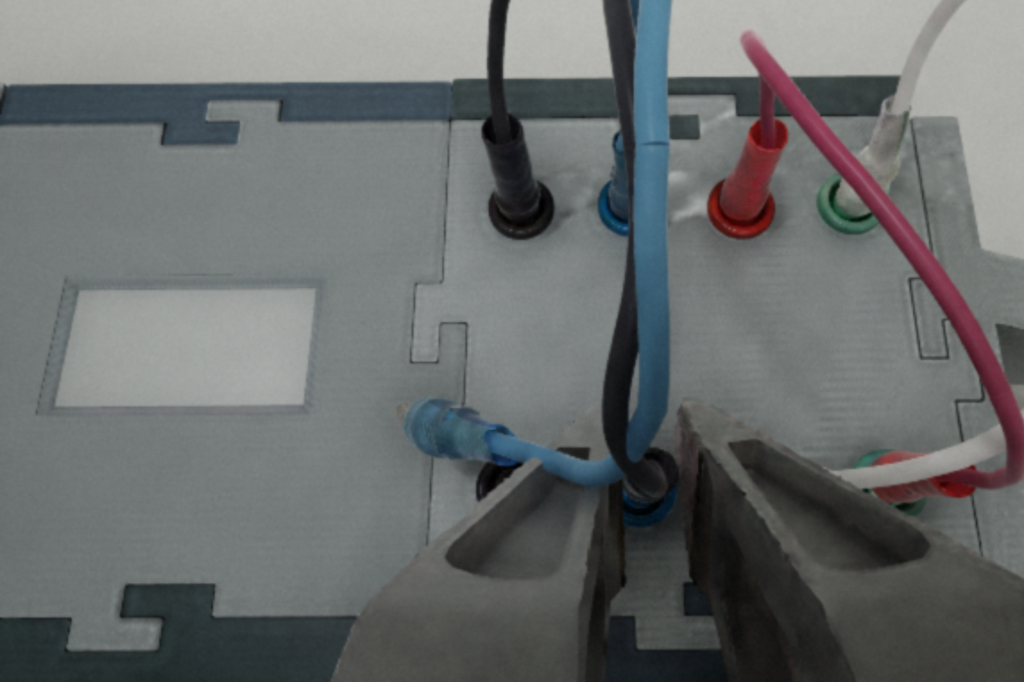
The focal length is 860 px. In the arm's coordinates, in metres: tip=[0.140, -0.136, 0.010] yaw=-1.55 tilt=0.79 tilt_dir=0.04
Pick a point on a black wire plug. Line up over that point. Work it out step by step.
Black wire plug: at (511, 199)
Going straight down, the gripper lands at: (640, 455)
Gap right in the image ~ -0.024 m
Gap up in the image ~ 0.048 m
Image right, in the arm's axes = (cos(yaw), sin(yaw)) = (cos(-1.55), sin(-1.55)) = (0.021, -1.000)
Image up, in the arm's axes = (-sin(yaw), cos(yaw)) = (1.000, 0.021)
Move = gap right * image right + gap up * image up = -0.024 * (0.021, -1.000) + 0.048 * (1.000, 0.021) = (0.047, 0.025) m
New position = tip + move = (0.140, -0.136) + (0.047, 0.025) = (0.187, -0.111) m
Distance to move = sqrt(0.047**2 + 0.025**2) = 0.053 m
Lined up to begin with (within 0.02 m)? 0.053 >= 0.02, so no
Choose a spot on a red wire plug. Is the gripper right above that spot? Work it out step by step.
Red wire plug: at (749, 197)
Going straight down, the gripper lands at: (640, 455)
Gap right in the image ~ 0.022 m
Gap up in the image ~ 0.048 m
Image right, in the arm's axes = (cos(yaw), sin(yaw)) = (cos(-1.55), sin(-1.55)) = (0.021, -1.000)
Image up, in the arm's axes = (-sin(yaw), cos(yaw)) = (1.000, 0.021)
Move = gap right * image right + gap up * image up = 0.022 * (0.021, -1.000) + 0.048 * (1.000, 0.021) = (0.048, -0.021) m
New position = tip + move = (0.140, -0.136) + (0.048, -0.021) = (0.188, -0.157) m
Distance to move = sqrt(0.048**2 + (-0.021)**2) = 0.052 m
Lined up (within 0.02 m)? 0.052 >= 0.02, so no
